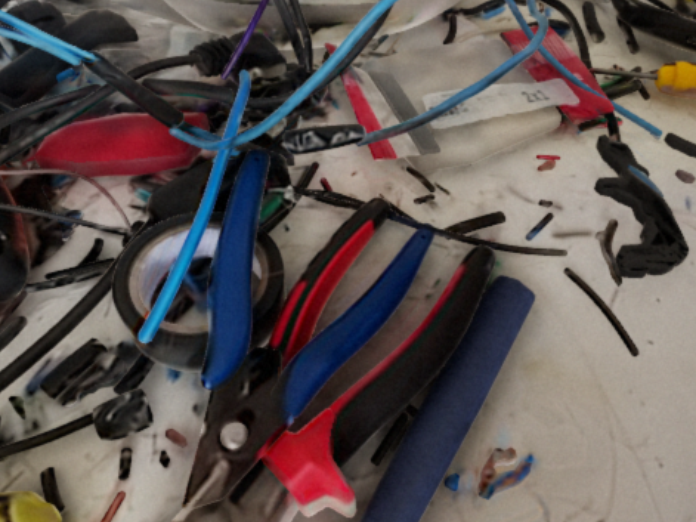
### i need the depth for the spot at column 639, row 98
Approximately 27.1 cm

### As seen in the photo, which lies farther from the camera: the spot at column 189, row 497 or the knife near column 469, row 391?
The knife near column 469, row 391

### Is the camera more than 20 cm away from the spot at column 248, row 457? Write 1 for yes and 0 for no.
0

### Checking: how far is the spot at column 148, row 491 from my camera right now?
Approximately 16.4 cm

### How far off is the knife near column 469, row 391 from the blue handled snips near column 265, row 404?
Approximately 6.2 cm

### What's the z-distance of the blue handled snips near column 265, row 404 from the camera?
Approximately 15.4 cm

